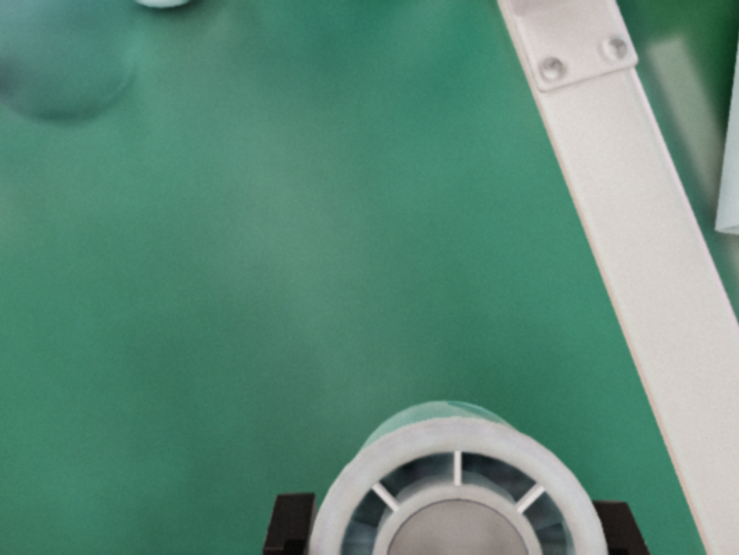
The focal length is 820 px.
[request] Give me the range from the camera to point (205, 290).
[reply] 0.300 metres.
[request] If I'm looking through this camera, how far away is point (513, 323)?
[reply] 0.294 metres.
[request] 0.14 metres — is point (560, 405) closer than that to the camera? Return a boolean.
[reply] False
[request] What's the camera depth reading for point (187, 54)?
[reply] 0.316 metres.
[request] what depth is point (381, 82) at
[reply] 0.312 metres.
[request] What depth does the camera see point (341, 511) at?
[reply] 0.158 metres.
